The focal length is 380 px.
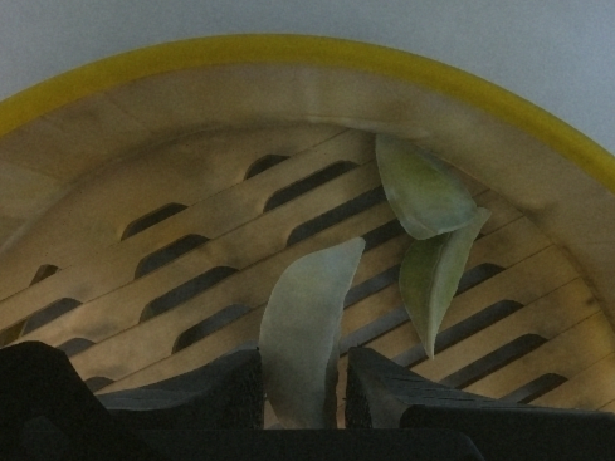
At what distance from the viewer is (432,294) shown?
113 mm

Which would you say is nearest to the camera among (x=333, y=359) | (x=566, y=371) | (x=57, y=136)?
(x=333, y=359)

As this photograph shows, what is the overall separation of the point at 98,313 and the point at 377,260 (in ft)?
0.322

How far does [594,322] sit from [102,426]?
15.9 cm

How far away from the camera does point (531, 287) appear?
131mm

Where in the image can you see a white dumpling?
(303, 288)

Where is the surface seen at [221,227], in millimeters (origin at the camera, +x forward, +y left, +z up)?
(135, 30, 1)

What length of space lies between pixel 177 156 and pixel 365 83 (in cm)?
7.3

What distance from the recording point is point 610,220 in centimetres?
9.9

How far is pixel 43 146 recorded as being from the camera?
11.0 cm

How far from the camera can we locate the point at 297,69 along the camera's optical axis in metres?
0.100

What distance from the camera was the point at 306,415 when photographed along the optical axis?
0.259ft

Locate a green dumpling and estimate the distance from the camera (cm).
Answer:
(434, 189), 11.2 cm

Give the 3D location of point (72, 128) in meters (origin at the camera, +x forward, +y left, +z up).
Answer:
(0.109, 0.065, 0.029)

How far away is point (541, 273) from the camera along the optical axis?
131 millimetres

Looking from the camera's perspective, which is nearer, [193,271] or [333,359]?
[333,359]

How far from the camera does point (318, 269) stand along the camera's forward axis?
94 millimetres
